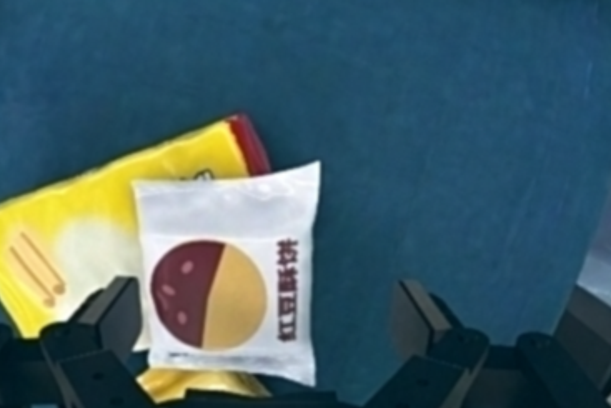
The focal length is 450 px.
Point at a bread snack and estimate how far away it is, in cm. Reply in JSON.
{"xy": [210, 318], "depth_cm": 18.4}
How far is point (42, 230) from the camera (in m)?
0.211
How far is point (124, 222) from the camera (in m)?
0.210
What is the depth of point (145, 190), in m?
0.194
